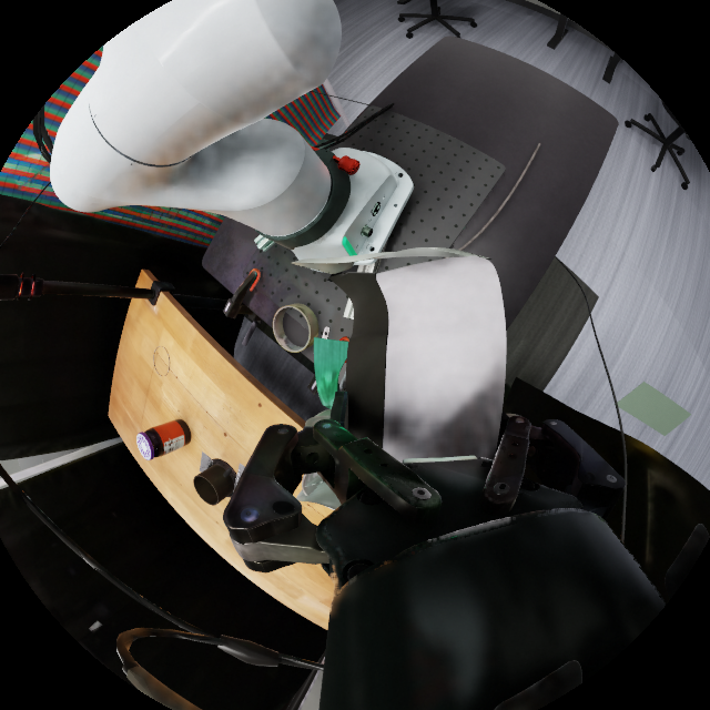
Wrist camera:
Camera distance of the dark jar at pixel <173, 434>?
52.4 cm
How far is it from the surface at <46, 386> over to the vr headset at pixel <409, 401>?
108.0 cm
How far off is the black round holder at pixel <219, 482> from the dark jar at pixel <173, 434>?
15.5 cm
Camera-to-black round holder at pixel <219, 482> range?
50.9 cm
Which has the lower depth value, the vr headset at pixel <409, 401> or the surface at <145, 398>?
the vr headset at pixel <409, 401>
